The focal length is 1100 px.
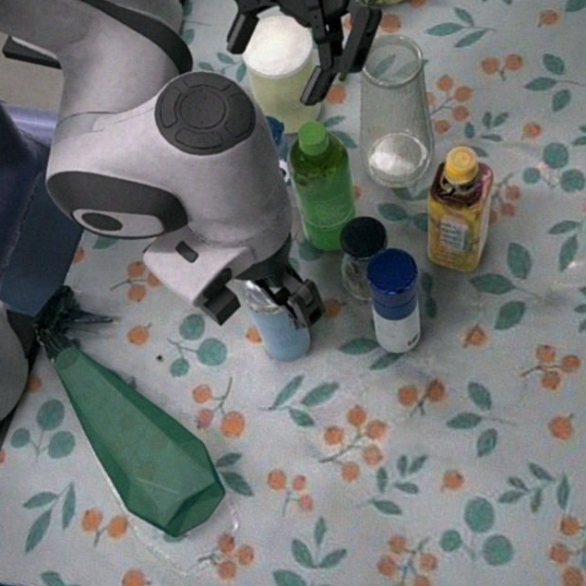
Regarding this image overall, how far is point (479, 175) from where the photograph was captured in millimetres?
1087

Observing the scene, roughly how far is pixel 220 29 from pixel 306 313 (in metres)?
0.547

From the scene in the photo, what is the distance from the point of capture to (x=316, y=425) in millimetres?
1172

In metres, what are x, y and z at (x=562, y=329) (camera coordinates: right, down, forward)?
(0.290, 0.040, 1.181)

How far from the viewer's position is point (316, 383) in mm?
1191

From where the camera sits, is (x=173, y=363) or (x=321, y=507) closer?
(x=321, y=507)

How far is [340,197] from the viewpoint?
3.748 ft

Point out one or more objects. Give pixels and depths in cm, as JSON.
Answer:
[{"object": "yellow bottle", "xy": [454, 201], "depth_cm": 108.4}, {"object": "translucent green container", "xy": [163, 469], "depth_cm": 107.9}, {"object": "blue-capped white bottle", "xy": [404, 322], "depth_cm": 111.5}, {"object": "clear glass vase", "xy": [388, 120], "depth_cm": 115.1}, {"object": "green bottle", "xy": [321, 185], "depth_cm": 110.5}]

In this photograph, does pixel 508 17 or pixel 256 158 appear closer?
pixel 256 158

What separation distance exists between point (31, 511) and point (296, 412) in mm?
302

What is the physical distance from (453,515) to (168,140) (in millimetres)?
541

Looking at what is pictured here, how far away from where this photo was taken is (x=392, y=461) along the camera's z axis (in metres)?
1.146

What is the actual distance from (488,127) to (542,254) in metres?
0.174

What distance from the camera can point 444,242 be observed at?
1166mm

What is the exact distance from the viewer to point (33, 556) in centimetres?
115.2

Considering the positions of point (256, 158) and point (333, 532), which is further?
point (333, 532)

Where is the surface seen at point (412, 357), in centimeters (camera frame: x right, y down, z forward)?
(12.9, 7.0, 118.9)

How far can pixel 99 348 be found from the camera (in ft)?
4.063
